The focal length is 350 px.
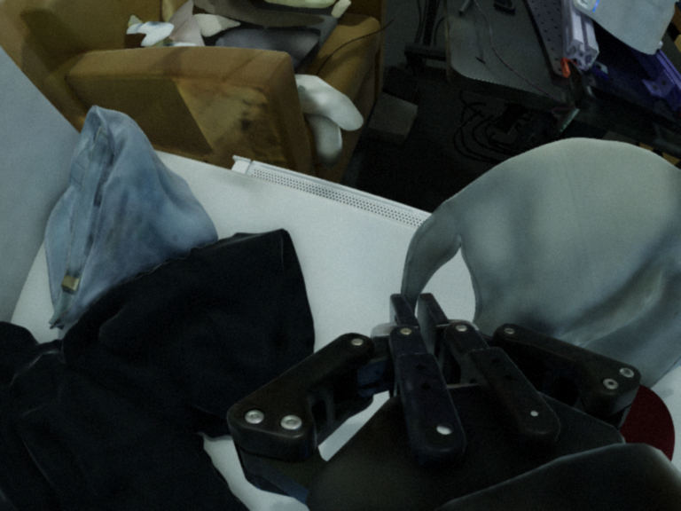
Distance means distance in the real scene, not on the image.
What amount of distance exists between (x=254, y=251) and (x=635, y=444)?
0.225 m

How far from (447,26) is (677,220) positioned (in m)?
0.451

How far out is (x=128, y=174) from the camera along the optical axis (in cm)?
19.7

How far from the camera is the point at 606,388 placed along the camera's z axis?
75 mm

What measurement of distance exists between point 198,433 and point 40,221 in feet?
0.936

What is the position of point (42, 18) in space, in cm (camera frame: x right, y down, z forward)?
(-64.3, -51.1, 41.5)

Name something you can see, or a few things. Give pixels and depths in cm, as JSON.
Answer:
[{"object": "blue grey clothing", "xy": [124, 204], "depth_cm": 19.7}]

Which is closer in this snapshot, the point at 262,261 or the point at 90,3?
the point at 262,261

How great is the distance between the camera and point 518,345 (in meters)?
0.108

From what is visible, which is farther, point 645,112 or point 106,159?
point 645,112

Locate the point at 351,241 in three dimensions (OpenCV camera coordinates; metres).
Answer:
(0.009, -0.011, 0.265)

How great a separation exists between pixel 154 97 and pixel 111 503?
0.672 m

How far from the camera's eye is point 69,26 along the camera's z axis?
1.622ft

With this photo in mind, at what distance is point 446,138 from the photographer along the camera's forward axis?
4.020 feet

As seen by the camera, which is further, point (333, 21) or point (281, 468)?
point (333, 21)

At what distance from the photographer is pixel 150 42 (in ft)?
1.794

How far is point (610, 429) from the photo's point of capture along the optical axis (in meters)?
0.063

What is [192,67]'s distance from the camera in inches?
19.31
